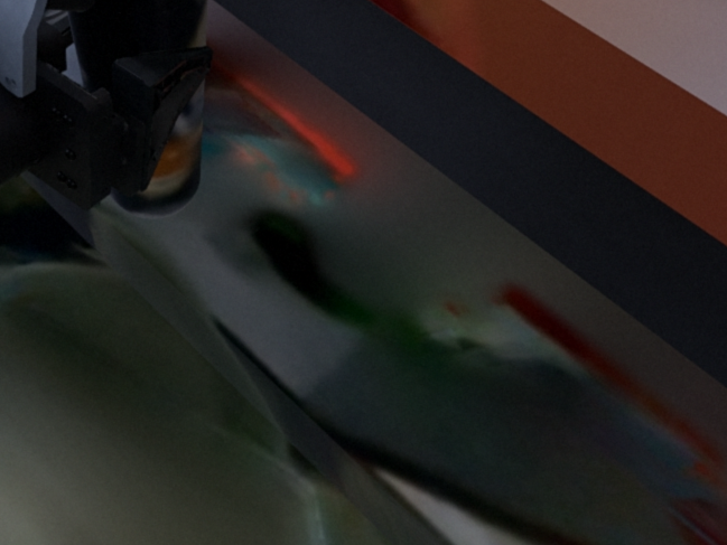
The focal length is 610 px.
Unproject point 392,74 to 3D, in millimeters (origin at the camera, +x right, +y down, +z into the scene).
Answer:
(24, -170, 507)

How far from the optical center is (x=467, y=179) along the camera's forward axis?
1.747ft

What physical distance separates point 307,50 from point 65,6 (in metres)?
0.369

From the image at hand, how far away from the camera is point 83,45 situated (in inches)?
10.99

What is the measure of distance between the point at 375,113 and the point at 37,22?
1.242ft

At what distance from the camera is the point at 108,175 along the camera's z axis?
0.261 m

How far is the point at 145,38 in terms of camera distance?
0.269 metres

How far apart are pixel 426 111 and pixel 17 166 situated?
35.0cm

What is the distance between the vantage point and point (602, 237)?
48.6 cm

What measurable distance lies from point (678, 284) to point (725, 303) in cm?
3.1

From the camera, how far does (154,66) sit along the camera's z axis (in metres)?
0.250

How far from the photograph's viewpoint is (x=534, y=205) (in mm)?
505

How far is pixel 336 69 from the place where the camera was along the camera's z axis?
21.42 inches

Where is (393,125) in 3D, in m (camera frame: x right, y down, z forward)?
(0.027, -0.135, 0.545)

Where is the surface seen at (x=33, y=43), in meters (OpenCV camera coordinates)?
(-0.119, -0.083, 0.203)

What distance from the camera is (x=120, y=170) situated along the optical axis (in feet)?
0.892
